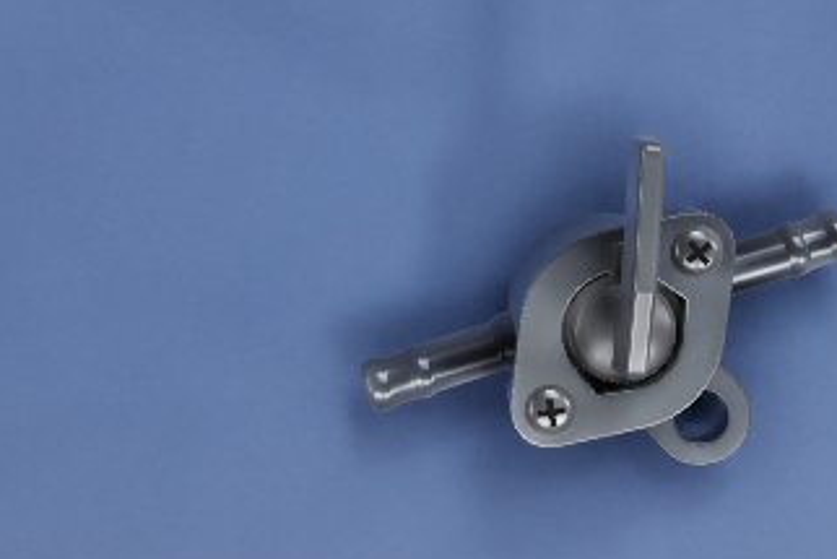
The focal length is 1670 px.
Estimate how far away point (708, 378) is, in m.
0.18
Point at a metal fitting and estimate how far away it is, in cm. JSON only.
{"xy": [596, 289], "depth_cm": 17.4}
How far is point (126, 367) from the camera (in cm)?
19.1
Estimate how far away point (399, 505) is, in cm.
19.3
